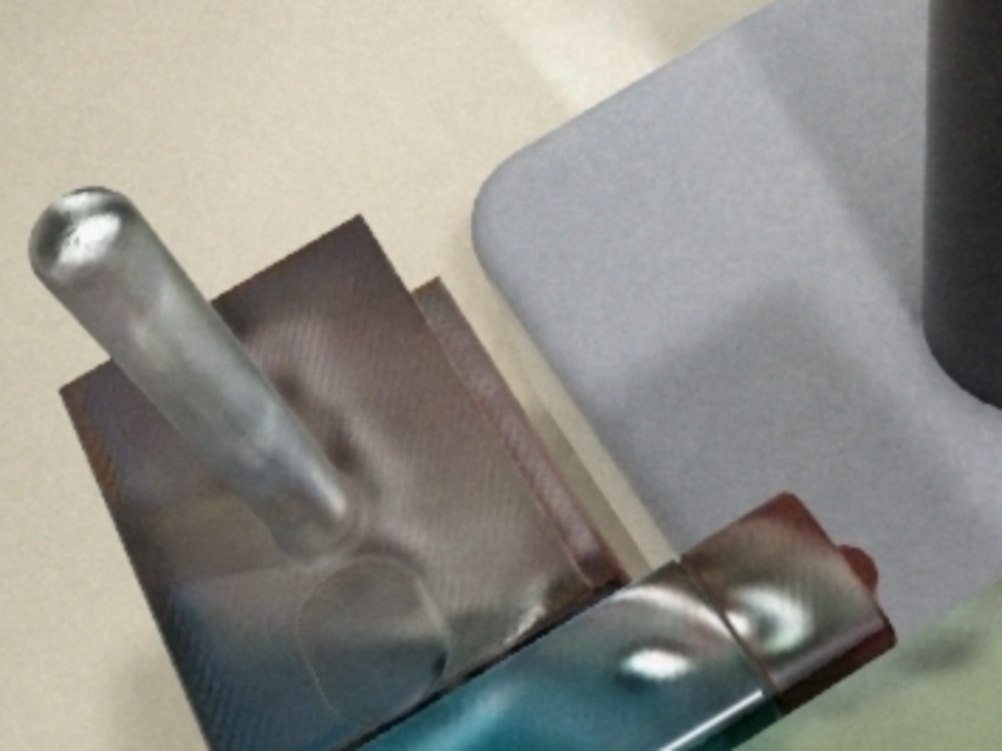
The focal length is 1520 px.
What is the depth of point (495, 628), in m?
0.178
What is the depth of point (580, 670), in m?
0.167
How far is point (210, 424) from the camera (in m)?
0.157
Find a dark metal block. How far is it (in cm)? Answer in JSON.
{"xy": [376, 441], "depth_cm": 19.4}
